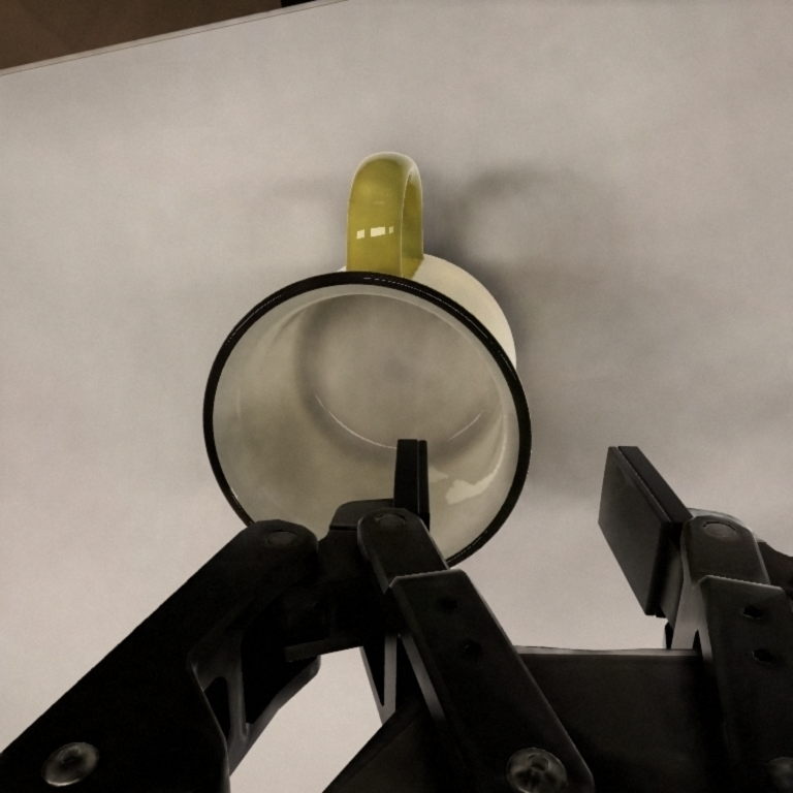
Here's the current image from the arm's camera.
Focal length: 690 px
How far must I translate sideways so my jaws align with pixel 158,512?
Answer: left by 143 mm
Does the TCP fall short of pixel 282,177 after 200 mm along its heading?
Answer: nope
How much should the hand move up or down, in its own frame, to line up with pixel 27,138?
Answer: up by 80 mm
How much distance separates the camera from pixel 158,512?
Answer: 324 mm
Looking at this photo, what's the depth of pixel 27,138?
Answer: 276 mm
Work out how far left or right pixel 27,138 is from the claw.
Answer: left by 180 mm
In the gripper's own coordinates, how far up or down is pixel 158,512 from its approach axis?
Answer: down by 85 mm
